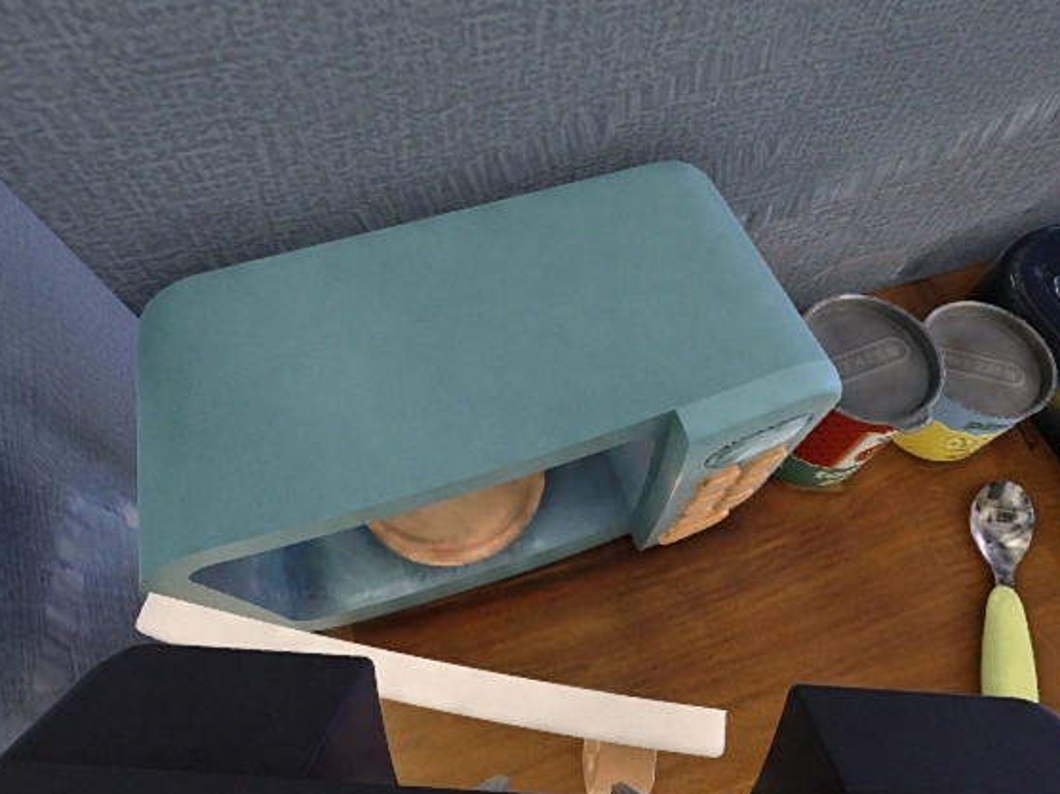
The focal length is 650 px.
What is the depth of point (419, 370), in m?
0.203
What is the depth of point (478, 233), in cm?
22.8
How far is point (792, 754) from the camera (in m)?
0.047
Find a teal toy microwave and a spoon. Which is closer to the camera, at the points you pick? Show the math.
Teal toy microwave: at (611, 277), depth ≈ 22.1 cm
Spoon: at (1001, 501), depth ≈ 34.3 cm
Comparison: 22.1 < 34.3
Answer: teal toy microwave
